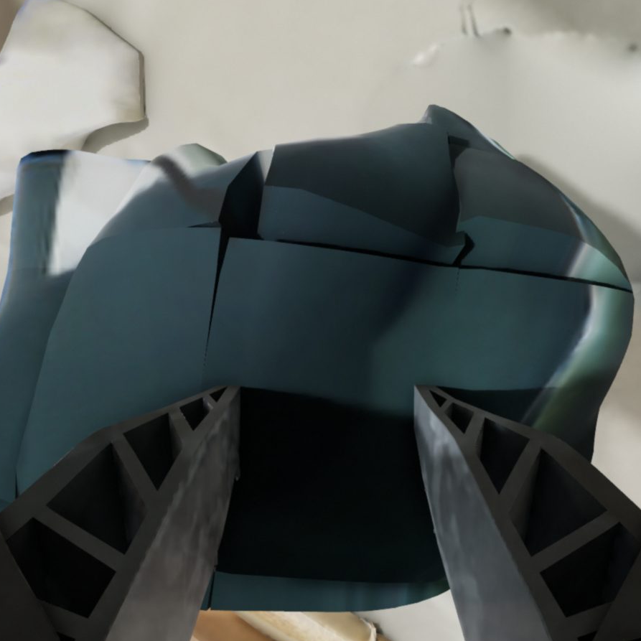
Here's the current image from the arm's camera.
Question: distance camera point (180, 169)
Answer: 6 inches

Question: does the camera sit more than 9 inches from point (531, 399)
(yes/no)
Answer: no

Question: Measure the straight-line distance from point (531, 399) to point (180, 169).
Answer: 4 inches

